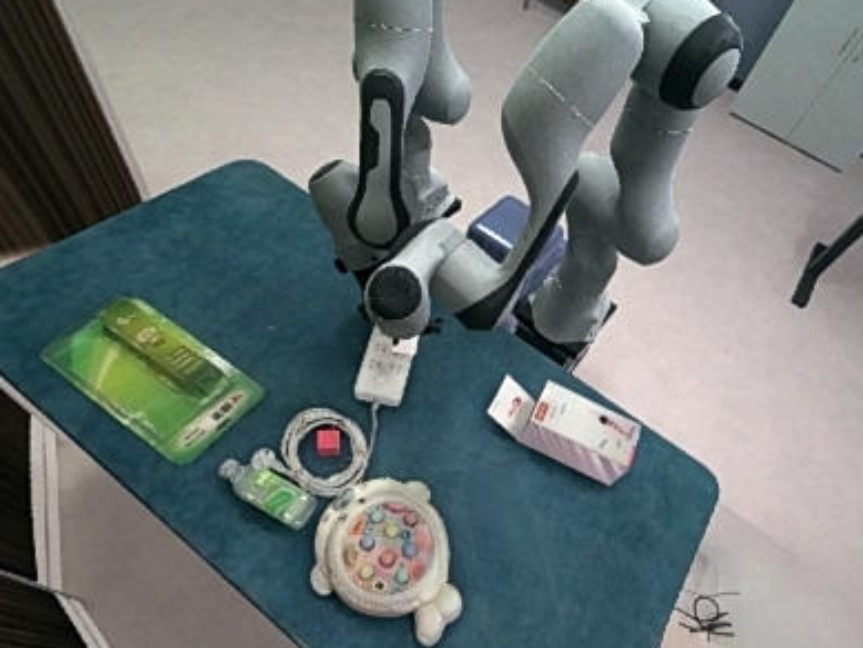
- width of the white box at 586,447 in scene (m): 0.136
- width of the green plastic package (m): 0.199
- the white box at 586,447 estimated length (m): 0.287
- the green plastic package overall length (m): 0.345
